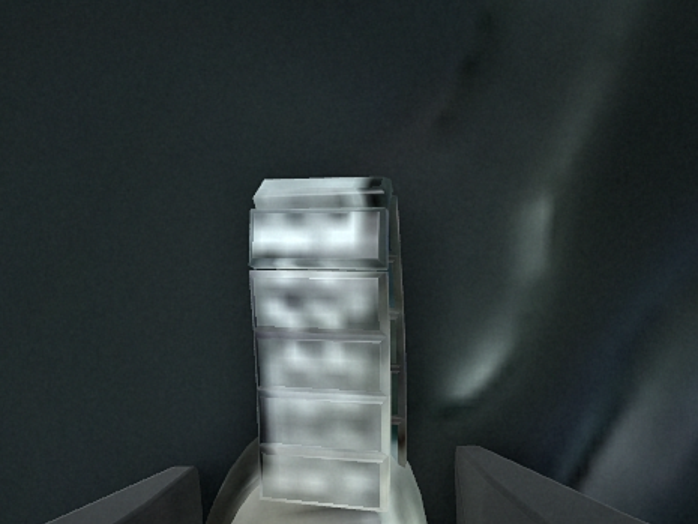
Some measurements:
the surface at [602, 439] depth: 7 cm.
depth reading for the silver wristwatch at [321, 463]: 6 cm.
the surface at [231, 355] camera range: 8 cm.
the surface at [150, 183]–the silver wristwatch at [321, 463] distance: 4 cm.
